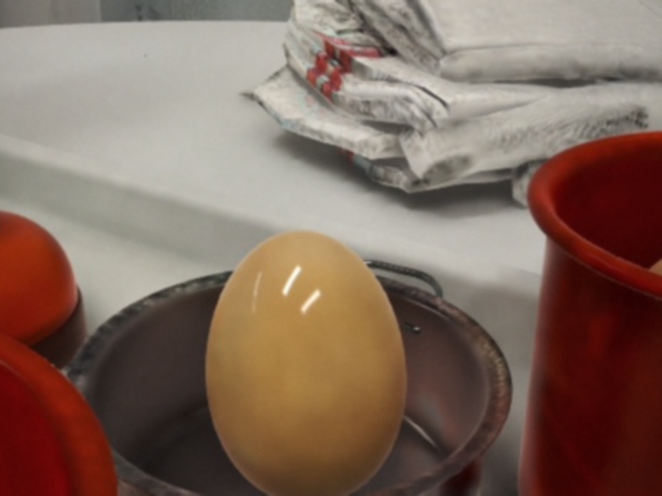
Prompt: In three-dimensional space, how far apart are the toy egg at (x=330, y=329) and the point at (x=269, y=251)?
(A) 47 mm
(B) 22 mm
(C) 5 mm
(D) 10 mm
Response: B

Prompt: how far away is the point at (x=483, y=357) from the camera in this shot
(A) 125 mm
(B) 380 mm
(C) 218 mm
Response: C

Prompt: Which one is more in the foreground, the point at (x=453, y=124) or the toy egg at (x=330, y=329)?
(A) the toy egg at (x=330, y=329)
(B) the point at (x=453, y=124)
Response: A

